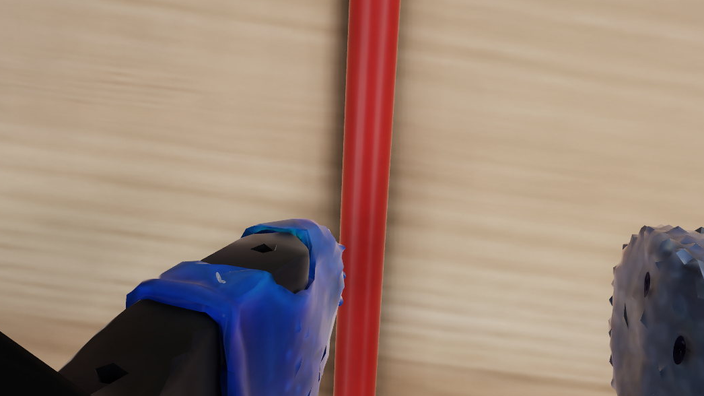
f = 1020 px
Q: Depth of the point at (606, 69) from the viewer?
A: Roughly 170 mm.
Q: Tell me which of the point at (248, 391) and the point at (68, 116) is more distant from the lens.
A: The point at (68, 116).
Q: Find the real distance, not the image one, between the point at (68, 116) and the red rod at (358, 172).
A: Roughly 51 mm.
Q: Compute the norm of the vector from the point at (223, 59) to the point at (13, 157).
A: Roughly 43 mm.
